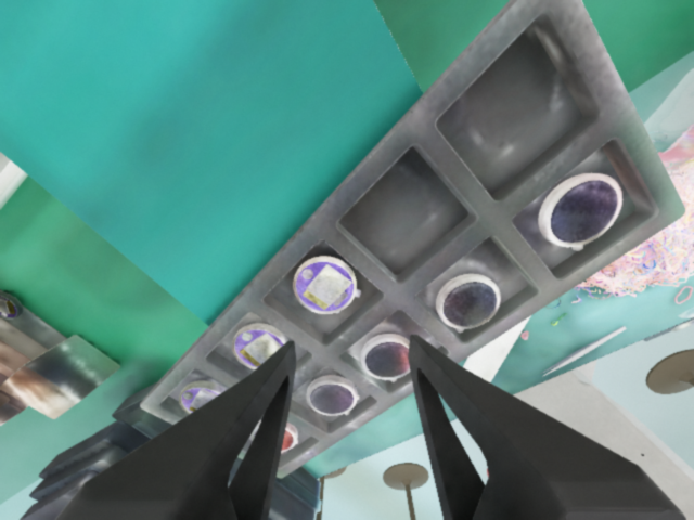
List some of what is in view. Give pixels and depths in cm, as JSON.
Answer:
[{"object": "shiny rectangular block", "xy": [47, 374], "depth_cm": 33.9}, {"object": "small round disc", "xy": [328, 275], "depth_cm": 17.1}]

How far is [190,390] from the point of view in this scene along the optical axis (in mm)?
220

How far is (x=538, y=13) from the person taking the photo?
113 millimetres

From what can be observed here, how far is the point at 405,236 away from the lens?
16.9 centimetres

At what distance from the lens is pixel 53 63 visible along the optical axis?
142 millimetres

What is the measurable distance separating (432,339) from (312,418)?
136 mm

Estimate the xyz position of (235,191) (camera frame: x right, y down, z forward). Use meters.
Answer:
(-0.076, -0.047, 0.170)

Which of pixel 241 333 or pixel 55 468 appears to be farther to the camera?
pixel 55 468

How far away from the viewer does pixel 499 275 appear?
180mm

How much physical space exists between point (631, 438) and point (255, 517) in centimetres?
66.9

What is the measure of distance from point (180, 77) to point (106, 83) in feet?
0.145

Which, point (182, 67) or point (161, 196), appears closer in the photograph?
point (182, 67)

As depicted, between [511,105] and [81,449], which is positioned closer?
[511,105]

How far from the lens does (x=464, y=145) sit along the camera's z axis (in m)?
0.146

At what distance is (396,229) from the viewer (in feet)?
0.547

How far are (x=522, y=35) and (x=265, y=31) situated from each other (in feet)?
0.441

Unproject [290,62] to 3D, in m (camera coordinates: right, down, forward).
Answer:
(-0.032, -0.113, 0.141)

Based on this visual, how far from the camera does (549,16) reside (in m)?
0.115
